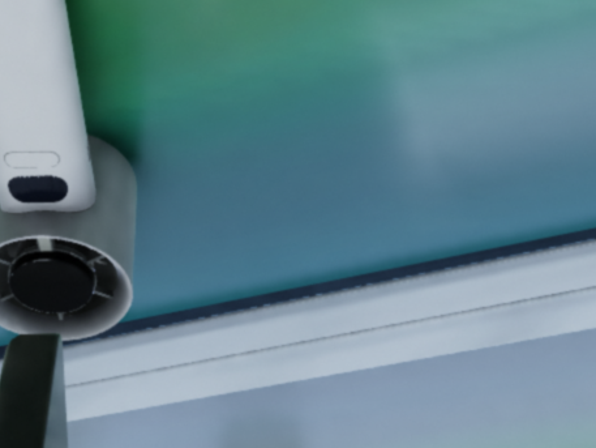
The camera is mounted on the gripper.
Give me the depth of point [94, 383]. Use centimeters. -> 63.2 centimeters
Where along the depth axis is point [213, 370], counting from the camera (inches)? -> 24.5 inches
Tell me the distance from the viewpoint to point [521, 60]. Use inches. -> 17.4 inches
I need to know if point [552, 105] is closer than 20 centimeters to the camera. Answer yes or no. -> no
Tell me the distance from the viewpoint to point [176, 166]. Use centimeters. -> 48.9 centimeters
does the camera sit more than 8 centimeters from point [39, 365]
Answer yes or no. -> yes
